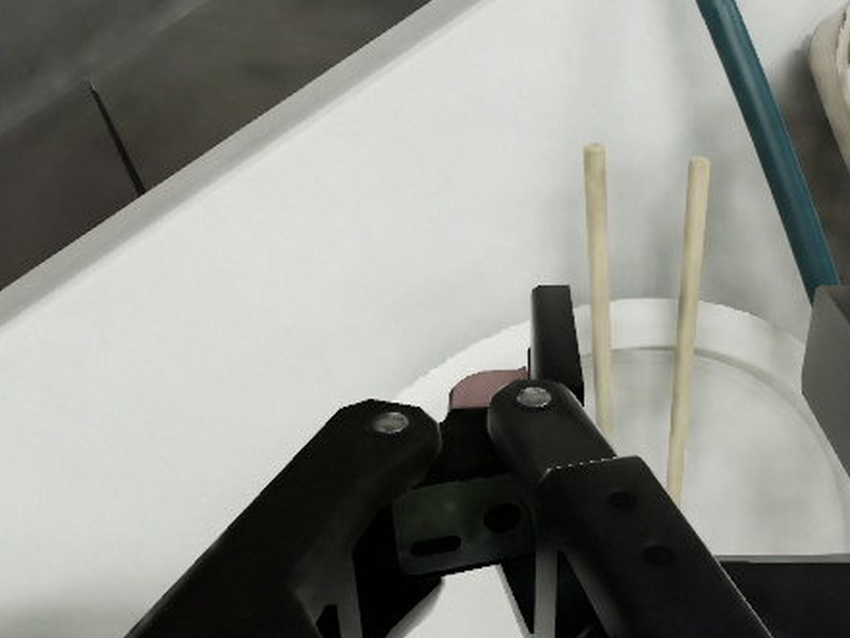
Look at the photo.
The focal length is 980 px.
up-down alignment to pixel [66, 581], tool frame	8.9 cm down
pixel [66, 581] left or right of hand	left
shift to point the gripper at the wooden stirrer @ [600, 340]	0.6 cm left and 3.9 cm down
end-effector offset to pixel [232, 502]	10.3 cm left, 7.8 cm down and 5.6 cm forward
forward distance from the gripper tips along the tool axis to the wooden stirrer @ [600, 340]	7.3 cm
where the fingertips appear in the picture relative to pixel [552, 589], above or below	above
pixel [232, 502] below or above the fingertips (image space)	below
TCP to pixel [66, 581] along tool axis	3.7 cm
